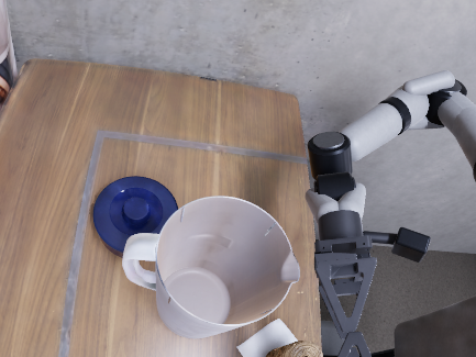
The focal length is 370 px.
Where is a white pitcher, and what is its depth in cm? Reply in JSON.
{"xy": [229, 245], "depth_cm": 56.0}
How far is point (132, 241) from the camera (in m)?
0.421
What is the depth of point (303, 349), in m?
0.517
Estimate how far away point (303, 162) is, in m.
0.843
